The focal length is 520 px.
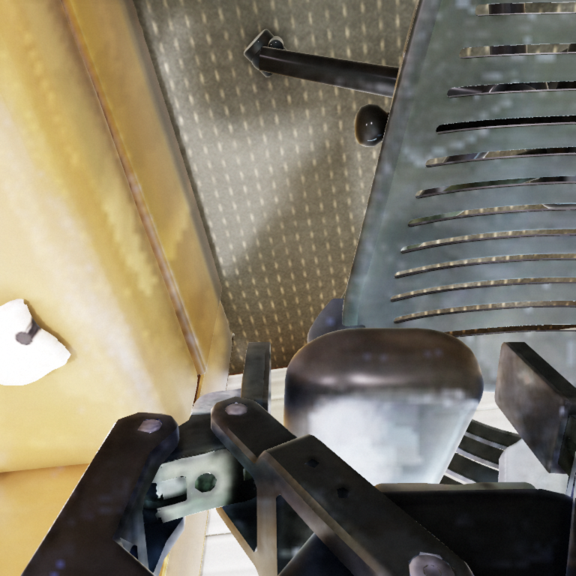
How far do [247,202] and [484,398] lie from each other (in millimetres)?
504

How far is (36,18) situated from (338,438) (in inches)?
17.18

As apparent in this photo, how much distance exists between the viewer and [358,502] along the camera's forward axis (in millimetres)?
81

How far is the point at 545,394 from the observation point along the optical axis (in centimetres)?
13.4

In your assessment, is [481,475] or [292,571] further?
[481,475]

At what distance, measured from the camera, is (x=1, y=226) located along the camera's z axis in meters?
0.440

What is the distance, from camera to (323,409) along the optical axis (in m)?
0.133

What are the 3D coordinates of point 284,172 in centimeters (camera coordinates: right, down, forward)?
(-0.6, -19.7, 87.8)

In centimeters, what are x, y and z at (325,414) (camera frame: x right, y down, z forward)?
(1.0, 3.3, 13.4)

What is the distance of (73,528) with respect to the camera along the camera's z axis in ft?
0.269

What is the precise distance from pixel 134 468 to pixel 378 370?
61 mm

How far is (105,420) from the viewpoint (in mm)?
579

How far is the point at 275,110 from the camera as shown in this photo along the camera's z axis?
2.694ft

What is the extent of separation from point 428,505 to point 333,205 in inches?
33.24

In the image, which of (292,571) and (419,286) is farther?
(419,286)

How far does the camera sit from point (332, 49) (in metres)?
0.772

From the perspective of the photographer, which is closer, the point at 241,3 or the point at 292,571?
the point at 292,571

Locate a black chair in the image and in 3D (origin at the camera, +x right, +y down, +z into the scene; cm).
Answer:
(362, 379), at (1.8, 2.2, 12.7)
